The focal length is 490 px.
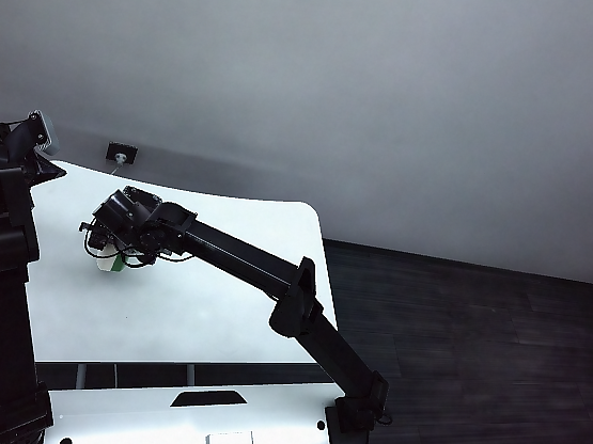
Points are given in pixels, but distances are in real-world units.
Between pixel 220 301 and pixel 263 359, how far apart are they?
16.3cm

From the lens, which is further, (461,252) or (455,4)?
(461,252)

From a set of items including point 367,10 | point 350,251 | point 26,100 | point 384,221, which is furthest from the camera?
point 350,251

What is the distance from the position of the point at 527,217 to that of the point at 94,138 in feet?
6.003

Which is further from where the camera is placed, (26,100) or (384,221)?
(384,221)

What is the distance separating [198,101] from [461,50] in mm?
767

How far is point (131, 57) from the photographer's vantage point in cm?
129.0

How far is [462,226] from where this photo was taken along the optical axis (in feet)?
7.307

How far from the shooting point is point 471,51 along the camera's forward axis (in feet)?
4.496

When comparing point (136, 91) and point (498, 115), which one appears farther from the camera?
point (498, 115)

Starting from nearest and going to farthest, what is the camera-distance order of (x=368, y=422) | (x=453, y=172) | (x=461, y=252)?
(x=368, y=422) → (x=453, y=172) → (x=461, y=252)

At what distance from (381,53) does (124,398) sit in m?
1.065

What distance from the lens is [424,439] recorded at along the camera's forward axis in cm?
194.9

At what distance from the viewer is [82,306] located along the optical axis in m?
0.989

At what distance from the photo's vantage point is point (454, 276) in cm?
253.5

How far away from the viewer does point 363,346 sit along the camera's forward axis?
2.053m

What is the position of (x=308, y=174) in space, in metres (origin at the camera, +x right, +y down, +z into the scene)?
(0.044, -0.174, 1.787)

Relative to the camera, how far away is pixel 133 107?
143.8cm

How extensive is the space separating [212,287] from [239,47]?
63.5cm

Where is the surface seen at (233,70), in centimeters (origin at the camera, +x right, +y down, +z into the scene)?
(-17.4, -41.9, 135.6)

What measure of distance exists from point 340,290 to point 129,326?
126.6 centimetres

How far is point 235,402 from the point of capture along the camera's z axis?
934 mm

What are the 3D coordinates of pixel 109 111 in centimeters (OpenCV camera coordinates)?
(-54.8, -32.4, 144.4)
